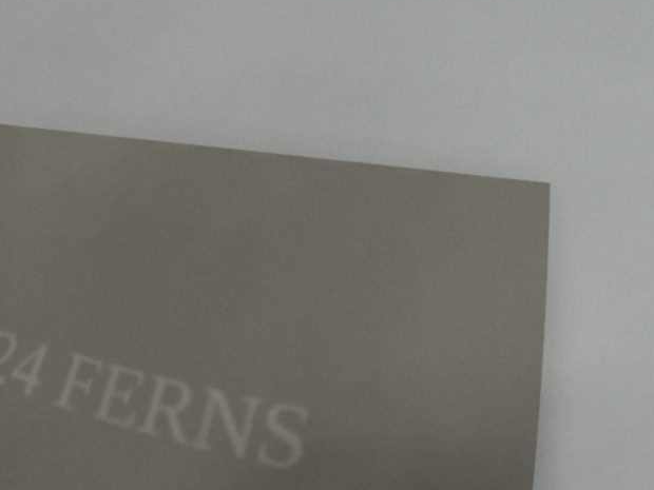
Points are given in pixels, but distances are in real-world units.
How far is it from point (x=25, y=130) over to point (x=141, y=332)? Answer in a sentence.
My estimate is 0.082 m.
So how far away from us is point (x=407, y=410) in this picture? Answer in a sentence.
The camera is 0.118 m from point (x=407, y=410).
From where the camera is, is point (x=25, y=130) the more distant one compared to point (x=141, y=332)? Return a boolean.
True
For this image, determine the depth of point (x=397, y=407). Tell me briefly.
Around 0.119 m.
Could you estimate how far point (x=258, y=258) is from the camera? Tell me briefly.
Depth: 0.140 m.
